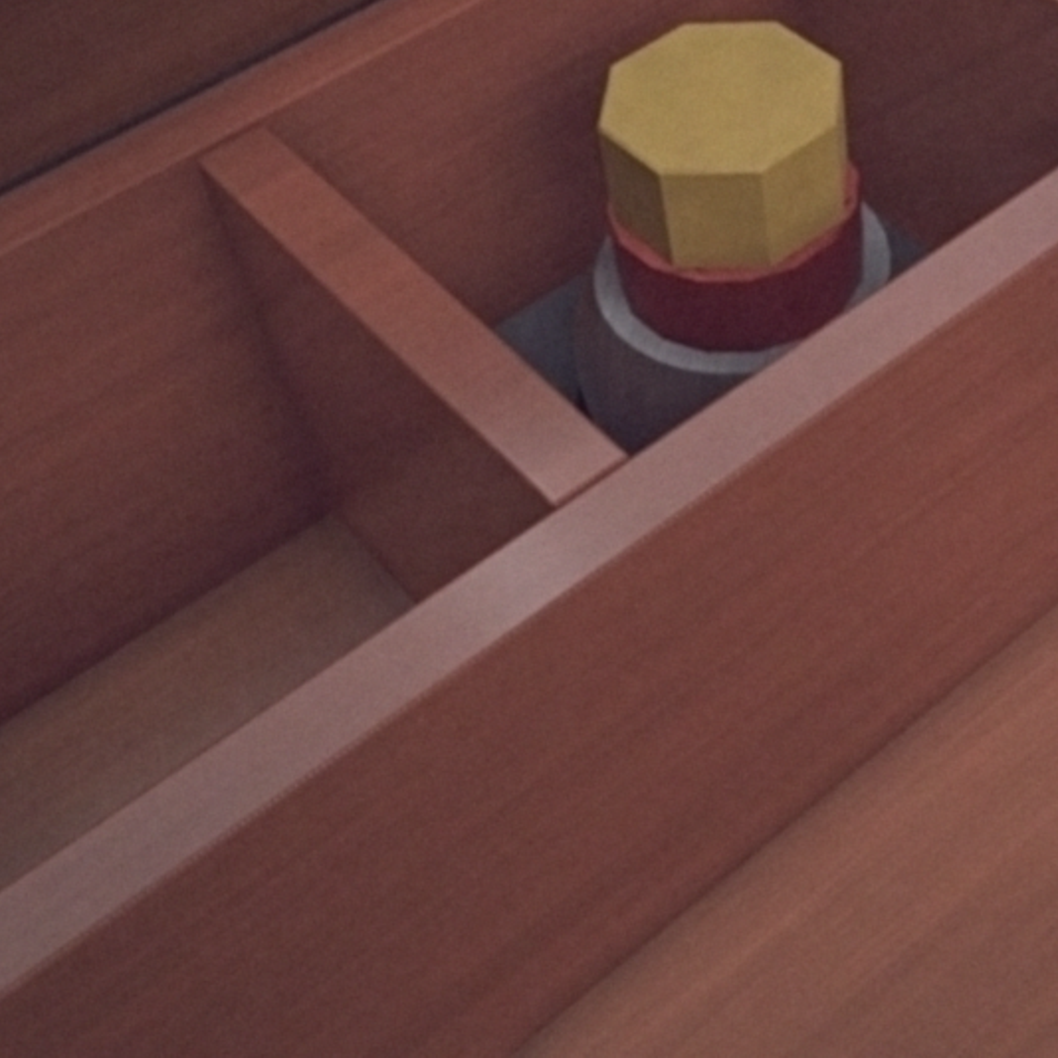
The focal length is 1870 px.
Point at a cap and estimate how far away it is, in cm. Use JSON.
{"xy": [757, 177], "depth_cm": 15.1}
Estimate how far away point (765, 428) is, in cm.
13.2
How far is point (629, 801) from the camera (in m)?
0.142
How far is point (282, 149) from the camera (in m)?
0.158
